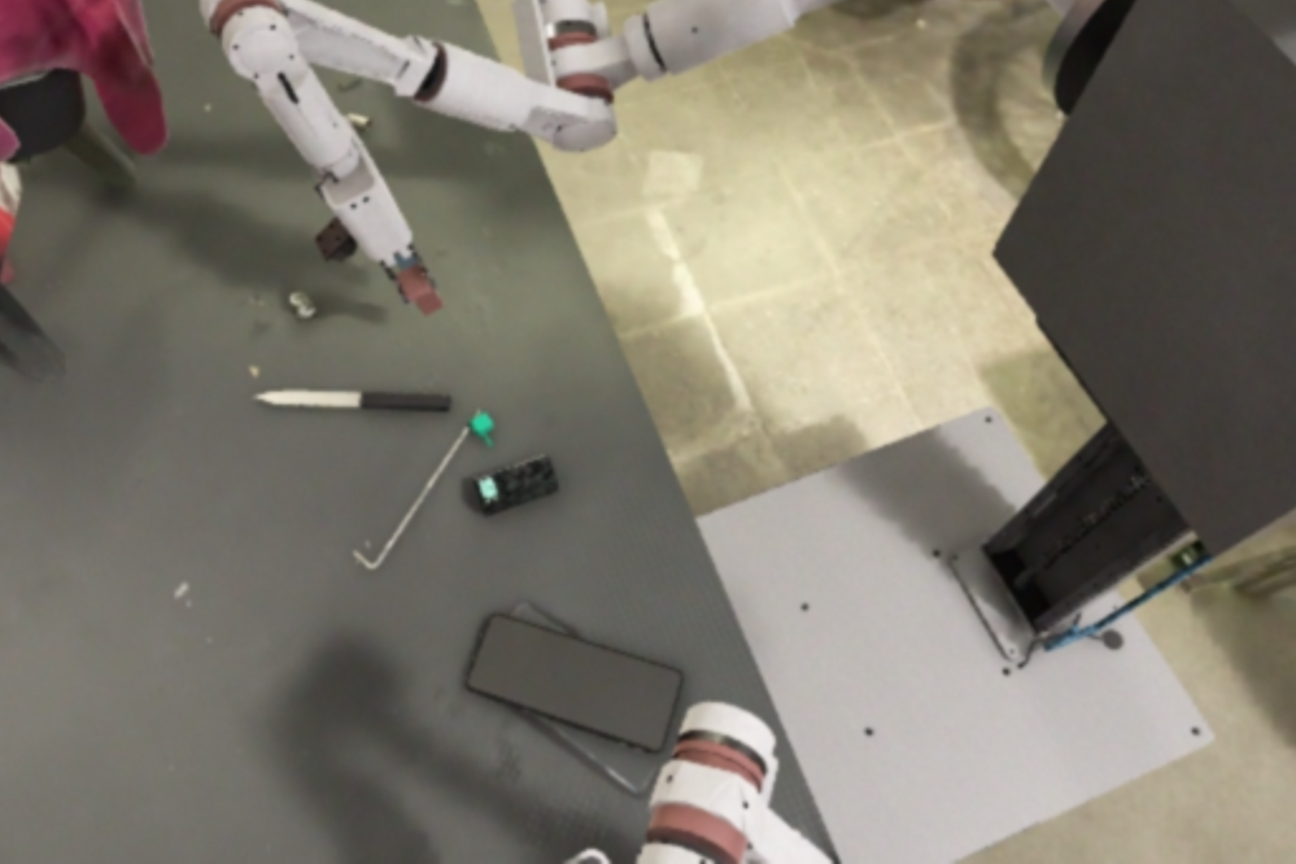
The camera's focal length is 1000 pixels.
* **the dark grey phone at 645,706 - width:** 7.1 cm.
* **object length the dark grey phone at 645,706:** 17.8 cm.
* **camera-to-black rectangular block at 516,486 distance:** 92.7 cm.
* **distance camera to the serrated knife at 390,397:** 99.0 cm.
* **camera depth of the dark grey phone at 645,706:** 84.8 cm.
